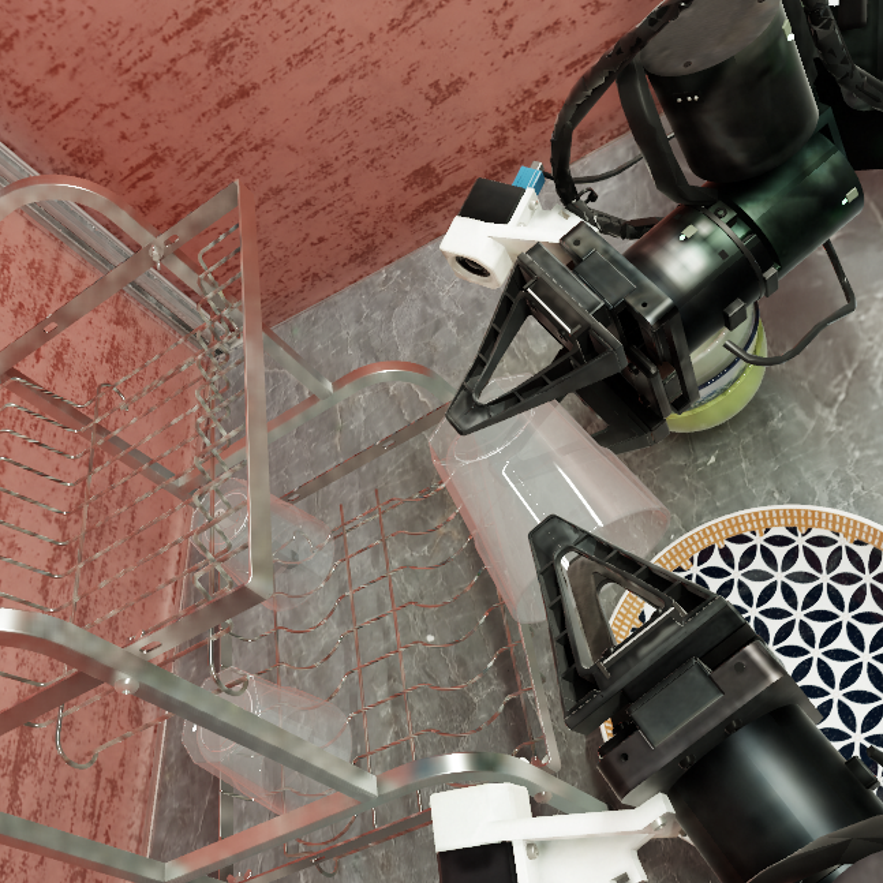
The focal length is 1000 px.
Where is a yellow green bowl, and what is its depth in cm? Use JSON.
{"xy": [696, 418], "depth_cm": 65.7}
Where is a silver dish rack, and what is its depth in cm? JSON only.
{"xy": [182, 695], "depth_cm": 43.5}
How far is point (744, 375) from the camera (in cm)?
64.2
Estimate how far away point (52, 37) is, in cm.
92.0
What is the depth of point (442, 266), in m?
0.999
